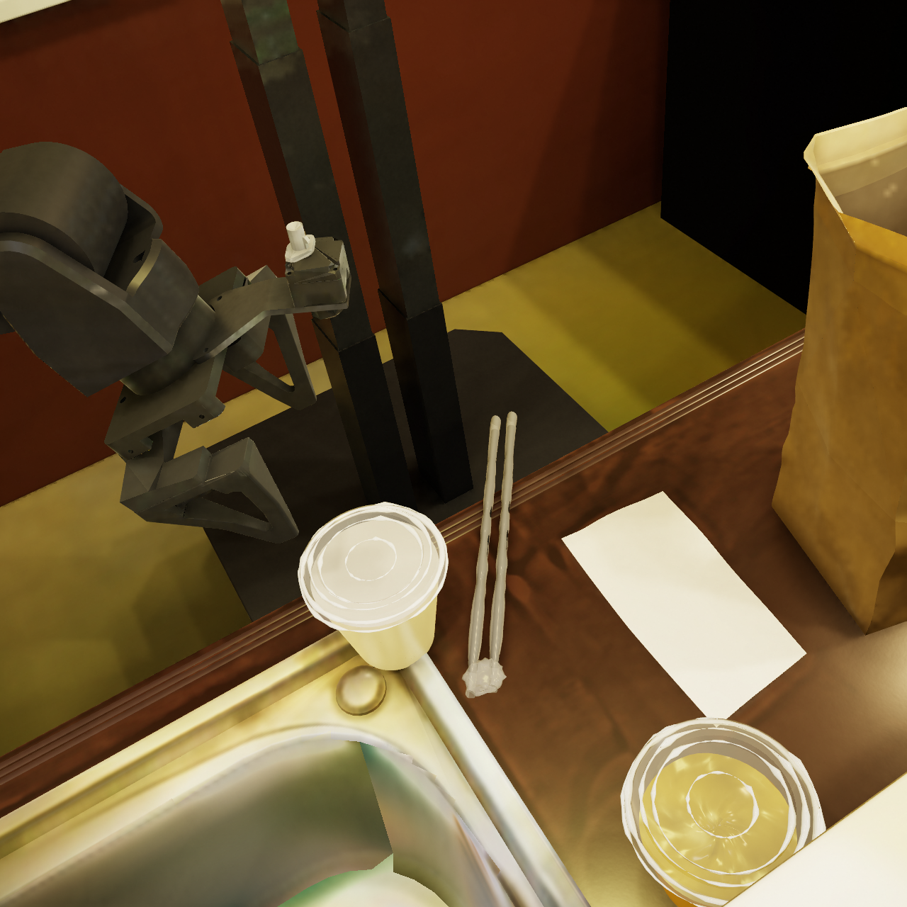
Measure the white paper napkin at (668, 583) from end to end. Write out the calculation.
Physical span ≈ 15.6 cm
Endpoints: (608, 514), (760, 690)
Span in the image = √((760 - 608)² + (690 - 514)²) = 233 px
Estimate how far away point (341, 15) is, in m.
0.871
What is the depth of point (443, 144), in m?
1.859
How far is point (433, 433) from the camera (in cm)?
126.4
